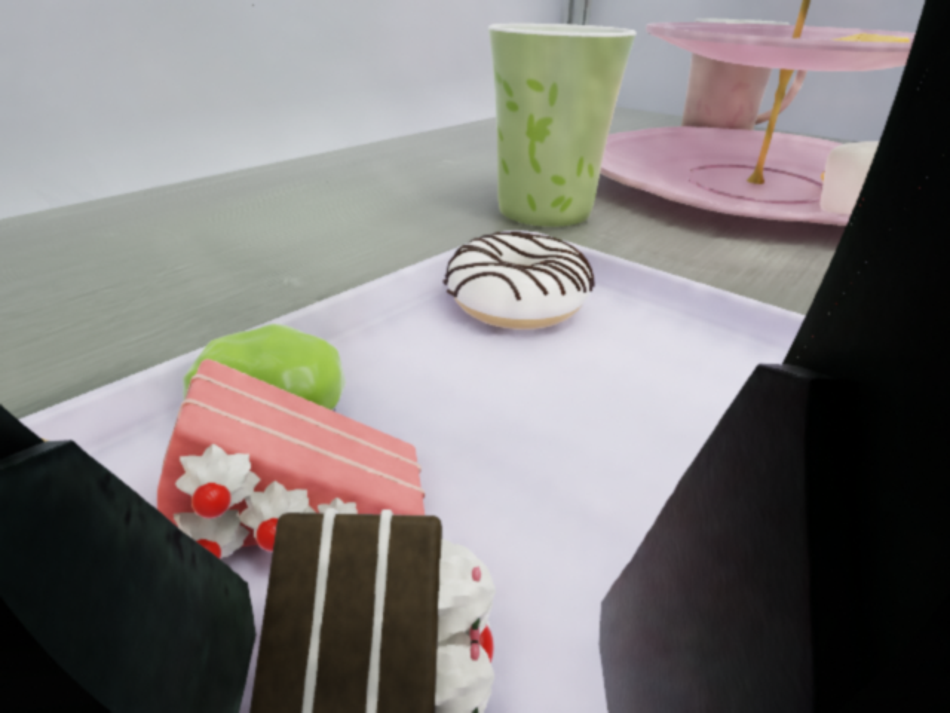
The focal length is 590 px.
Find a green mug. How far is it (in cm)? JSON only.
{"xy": [563, 168], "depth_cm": 35.6}
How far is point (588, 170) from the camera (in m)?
0.36
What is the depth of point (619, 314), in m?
0.28
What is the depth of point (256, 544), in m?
0.16
